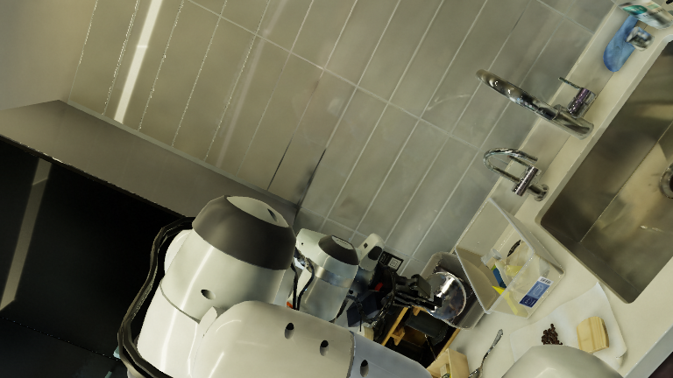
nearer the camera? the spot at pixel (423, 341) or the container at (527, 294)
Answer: the container at (527, 294)
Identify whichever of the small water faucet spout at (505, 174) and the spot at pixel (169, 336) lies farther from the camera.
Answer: the small water faucet spout at (505, 174)
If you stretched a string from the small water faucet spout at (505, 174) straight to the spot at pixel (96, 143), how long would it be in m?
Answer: 1.096 meters
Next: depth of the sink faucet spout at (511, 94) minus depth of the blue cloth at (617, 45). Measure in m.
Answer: -0.186 meters
